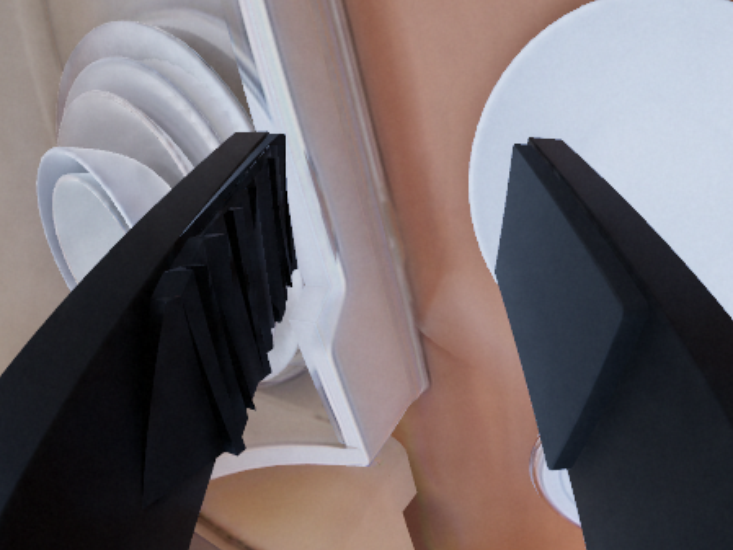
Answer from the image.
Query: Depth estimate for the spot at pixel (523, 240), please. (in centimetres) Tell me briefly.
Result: The spot at pixel (523, 240) sits 6.8 centimetres from the camera.
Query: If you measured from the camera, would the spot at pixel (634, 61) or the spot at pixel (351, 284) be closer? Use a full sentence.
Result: When the spot at pixel (634, 61) and the spot at pixel (351, 284) are compared by distance to the camera, the closer is the spot at pixel (634, 61).
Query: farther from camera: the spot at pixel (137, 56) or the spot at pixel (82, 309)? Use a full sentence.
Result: Of the pair the spot at pixel (137, 56) and the spot at pixel (82, 309), the one farther out is the spot at pixel (137, 56).
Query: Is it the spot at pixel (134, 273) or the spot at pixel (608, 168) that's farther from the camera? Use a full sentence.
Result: Measured from the camera, the farther of the spot at pixel (134, 273) and the spot at pixel (608, 168) is the spot at pixel (608, 168).
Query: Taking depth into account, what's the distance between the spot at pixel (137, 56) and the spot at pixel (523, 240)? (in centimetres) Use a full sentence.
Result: As the crow flies, the spot at pixel (137, 56) to the spot at pixel (523, 240) is 22.5 centimetres.
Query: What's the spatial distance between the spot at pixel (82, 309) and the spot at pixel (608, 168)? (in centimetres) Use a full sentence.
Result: The spot at pixel (608, 168) lies at a distance from the spot at pixel (82, 309) of about 17.9 centimetres.
